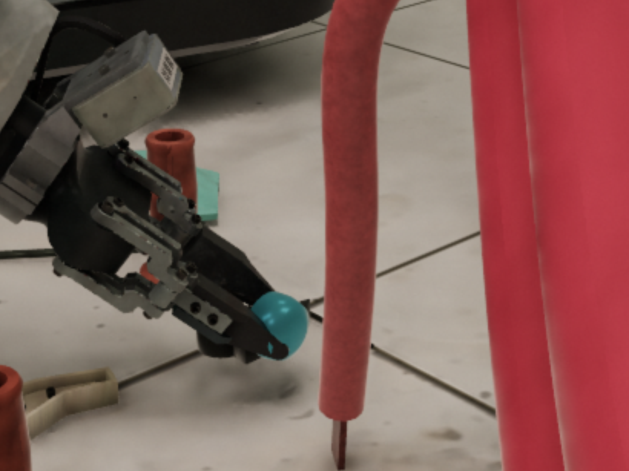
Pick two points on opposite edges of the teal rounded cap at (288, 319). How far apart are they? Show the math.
Physical size ≈ 2.9 cm
Endpoints: (270, 291), (303, 341)
Size in pixels = sqrt((303 - 270)^2 + (341 - 291)^2) = 60 px
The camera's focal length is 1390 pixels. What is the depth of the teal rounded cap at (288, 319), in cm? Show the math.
Depth = focal length * physical size / size in pixels = 1390 * 2.9 / 60 = 67.2 cm
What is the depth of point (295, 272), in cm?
81.6
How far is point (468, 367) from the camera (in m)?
0.712
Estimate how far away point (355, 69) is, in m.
0.498
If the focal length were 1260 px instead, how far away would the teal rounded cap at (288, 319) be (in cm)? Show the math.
Depth = focal length * physical size / size in pixels = 1260 * 2.9 / 60 = 60.9 cm
